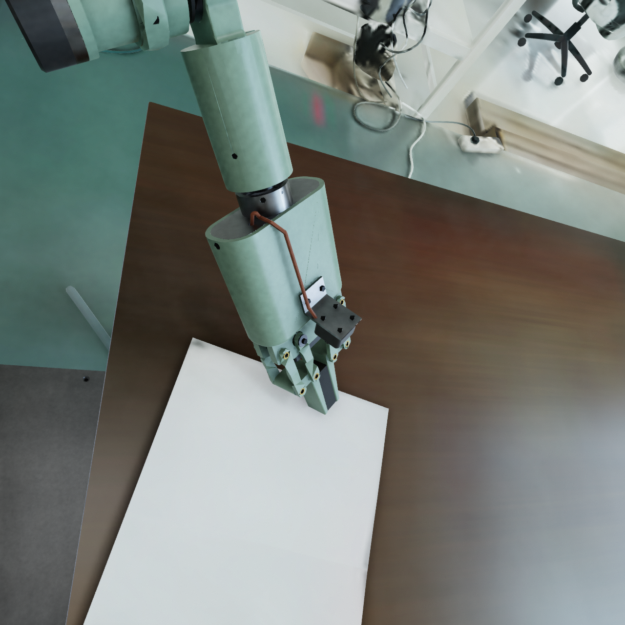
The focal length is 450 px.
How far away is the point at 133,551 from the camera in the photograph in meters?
0.337

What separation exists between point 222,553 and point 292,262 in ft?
0.791

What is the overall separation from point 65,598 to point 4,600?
0.073 meters

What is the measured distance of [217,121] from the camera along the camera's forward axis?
0.260 m

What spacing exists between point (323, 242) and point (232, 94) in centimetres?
12.4

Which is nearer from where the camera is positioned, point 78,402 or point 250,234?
point 250,234

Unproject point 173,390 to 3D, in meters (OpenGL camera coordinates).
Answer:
(-0.122, -0.068, -0.393)

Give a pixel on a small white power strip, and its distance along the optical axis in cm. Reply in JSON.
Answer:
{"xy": [476, 145], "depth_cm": 203.6}

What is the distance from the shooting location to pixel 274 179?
282mm

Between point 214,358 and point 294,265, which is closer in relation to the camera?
point 294,265

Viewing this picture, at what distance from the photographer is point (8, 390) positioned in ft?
2.240

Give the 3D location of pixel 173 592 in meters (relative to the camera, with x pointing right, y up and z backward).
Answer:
(-0.104, -0.211, -0.337)

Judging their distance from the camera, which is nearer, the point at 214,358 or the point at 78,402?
the point at 214,358

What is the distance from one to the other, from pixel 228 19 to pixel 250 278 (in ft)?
0.477

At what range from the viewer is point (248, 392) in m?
0.419

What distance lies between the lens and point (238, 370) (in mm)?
423

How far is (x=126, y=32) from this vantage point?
0.220m

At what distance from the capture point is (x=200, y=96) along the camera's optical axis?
0.841 ft
